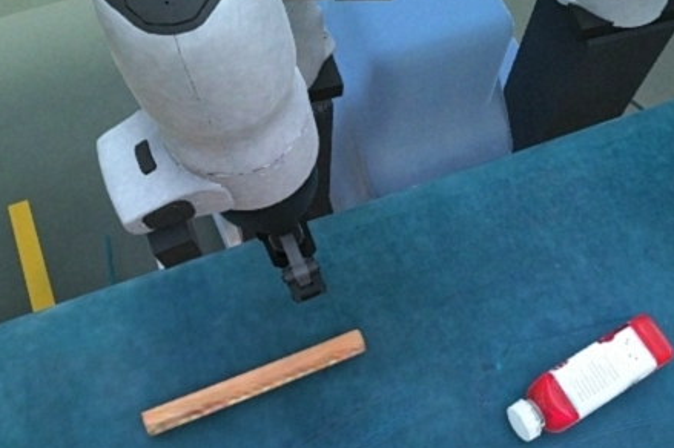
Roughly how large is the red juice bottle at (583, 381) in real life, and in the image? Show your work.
Real size ≈ 16.9 cm
Opposite edges: (534, 414), (661, 332)
Size in pixels = √((661 − 534)² + (414 − 332)²) = 151 px
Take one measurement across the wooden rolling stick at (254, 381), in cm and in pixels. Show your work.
Real size ≈ 24.2 cm
Opposite edges: (144, 425), (363, 340)
Size in pixels = √((363 − 144)² + (425 − 340)²) = 235 px
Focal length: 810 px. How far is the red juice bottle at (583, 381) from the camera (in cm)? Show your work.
Depth = focal length × real size / size in pixels = 810 × 16.9 / 151 = 90.7 cm
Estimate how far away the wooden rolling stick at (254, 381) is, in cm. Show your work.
Depth = focal length × real size / size in pixels = 810 × 24.2 / 235 = 83.4 cm
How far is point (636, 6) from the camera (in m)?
1.060
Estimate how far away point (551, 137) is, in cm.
131.5
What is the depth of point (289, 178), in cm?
48.0
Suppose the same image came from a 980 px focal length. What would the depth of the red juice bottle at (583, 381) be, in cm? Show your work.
Depth = focal length × real size / size in pixels = 980 × 16.9 / 151 = 109.7 cm
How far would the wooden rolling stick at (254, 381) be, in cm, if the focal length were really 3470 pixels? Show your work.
Depth = focal length × real size / size in pixels = 3470 × 24.2 / 235 = 357.3 cm
